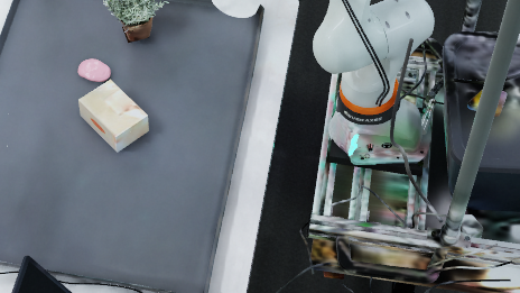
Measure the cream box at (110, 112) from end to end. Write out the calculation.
Actual size ≈ 14.9 cm
Opposite edges: (90, 92), (137, 139)
Apparent size = sqrt((137 - 90)^2 + (139 - 92)^2) = 66 px
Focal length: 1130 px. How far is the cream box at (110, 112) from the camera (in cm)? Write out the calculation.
Depth = focal length * actual size / apparent size = 1130 * 14.9 / 66 = 255.1 cm
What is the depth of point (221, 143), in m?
2.507
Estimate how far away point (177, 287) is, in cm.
228.7
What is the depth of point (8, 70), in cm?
264.8
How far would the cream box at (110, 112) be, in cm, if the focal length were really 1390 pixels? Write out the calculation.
Depth = focal length * actual size / apparent size = 1390 * 14.9 / 66 = 313.8 cm
